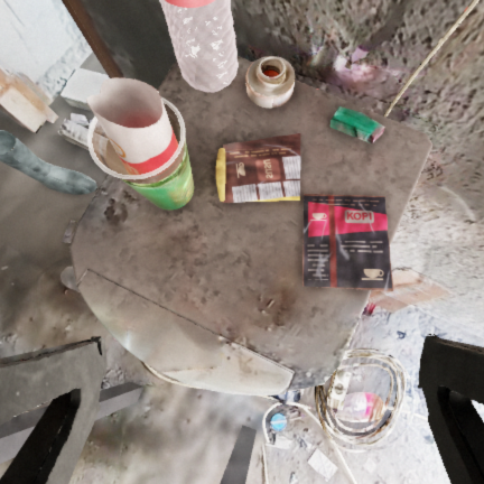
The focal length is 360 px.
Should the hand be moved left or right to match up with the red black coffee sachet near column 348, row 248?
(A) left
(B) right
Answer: (B) right
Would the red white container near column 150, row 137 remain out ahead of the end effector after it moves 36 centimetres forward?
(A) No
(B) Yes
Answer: (A) No
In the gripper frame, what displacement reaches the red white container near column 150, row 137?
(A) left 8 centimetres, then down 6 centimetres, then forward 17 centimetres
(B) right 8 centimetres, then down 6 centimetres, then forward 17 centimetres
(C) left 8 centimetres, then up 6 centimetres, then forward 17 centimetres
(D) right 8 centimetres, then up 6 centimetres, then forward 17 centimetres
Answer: (C) left 8 centimetres, then up 6 centimetres, then forward 17 centimetres
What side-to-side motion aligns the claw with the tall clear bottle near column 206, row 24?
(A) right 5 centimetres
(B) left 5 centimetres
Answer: (B) left 5 centimetres
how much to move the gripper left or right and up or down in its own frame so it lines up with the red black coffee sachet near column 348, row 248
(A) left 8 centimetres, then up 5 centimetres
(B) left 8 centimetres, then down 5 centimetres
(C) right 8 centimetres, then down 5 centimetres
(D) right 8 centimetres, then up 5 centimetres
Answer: (C) right 8 centimetres, then down 5 centimetres
